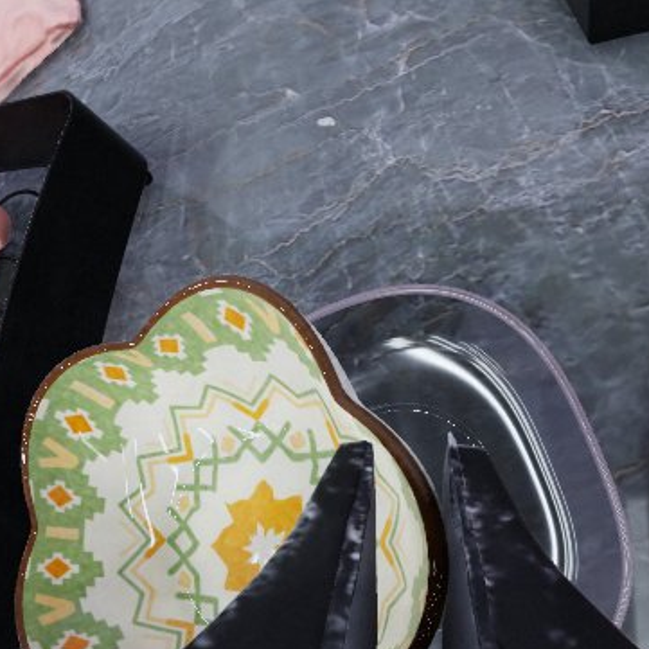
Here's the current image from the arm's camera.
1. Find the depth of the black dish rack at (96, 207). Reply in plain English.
It's 20.6 centimetres away.
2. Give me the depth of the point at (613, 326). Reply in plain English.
17.1 centimetres from the camera.
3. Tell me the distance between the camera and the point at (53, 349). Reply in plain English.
Looks like 19.3 centimetres.
